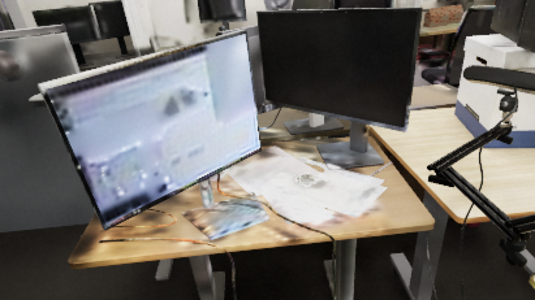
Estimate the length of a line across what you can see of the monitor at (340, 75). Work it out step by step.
True size ~ 52.0 cm
Edge pixels: (339, 9), (343, 168)
Size in pixels = sqrt((343 - 339)**2 + (168 - 9)**2) = 159 px
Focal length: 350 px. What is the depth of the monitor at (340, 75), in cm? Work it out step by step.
Depth = focal length * true size / size in pixels = 350 * 52.0 / 159 = 114.5 cm
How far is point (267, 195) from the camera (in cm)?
112.7
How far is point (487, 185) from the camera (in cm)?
97.8
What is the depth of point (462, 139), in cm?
123.1
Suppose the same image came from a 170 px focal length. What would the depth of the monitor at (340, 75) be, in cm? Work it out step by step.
Depth = focal length * true size / size in pixels = 170 * 52.0 / 159 = 55.6 cm
